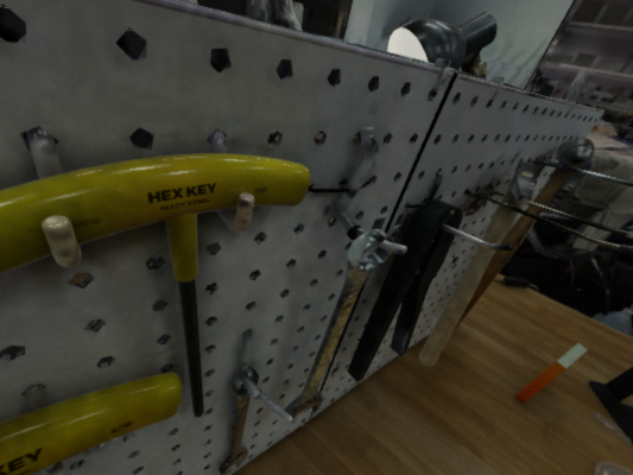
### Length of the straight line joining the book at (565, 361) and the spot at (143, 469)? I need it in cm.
54.6 cm.

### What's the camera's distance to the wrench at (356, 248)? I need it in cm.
14.6 cm.

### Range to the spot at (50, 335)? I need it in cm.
10.0 cm.

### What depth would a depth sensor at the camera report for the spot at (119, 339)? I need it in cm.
12.2 cm.

